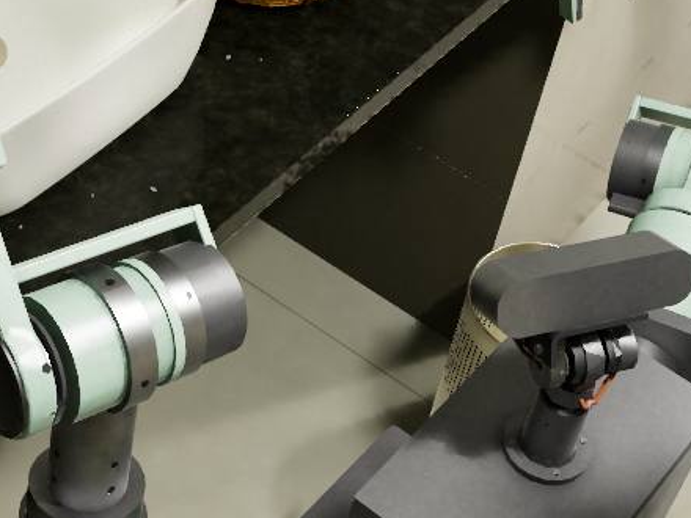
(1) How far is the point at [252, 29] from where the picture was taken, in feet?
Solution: 5.3
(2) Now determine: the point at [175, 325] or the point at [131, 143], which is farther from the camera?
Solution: point at [131, 143]
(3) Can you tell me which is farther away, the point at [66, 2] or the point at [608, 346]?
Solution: point at [66, 2]
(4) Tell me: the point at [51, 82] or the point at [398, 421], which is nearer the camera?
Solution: point at [51, 82]
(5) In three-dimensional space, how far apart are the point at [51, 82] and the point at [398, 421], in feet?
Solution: 3.1
